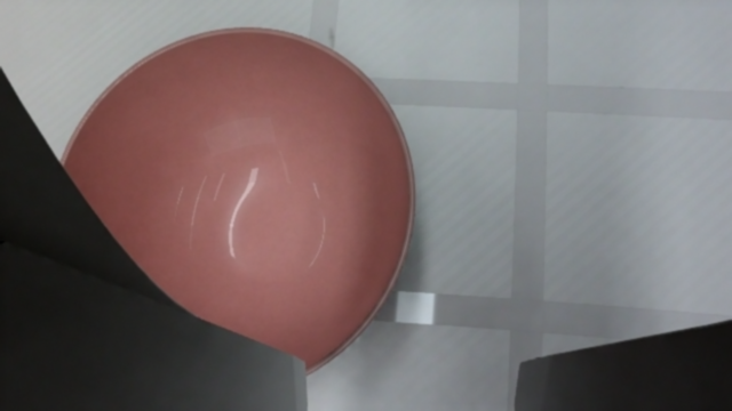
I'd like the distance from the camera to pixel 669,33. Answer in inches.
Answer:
Around 8.8 inches.
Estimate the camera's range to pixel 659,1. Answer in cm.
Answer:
Maybe 22.6 centimeters.
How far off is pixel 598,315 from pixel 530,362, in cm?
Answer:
11.9 centimeters or so.
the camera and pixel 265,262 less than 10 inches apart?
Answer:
Yes.
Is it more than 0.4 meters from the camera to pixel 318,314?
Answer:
No.
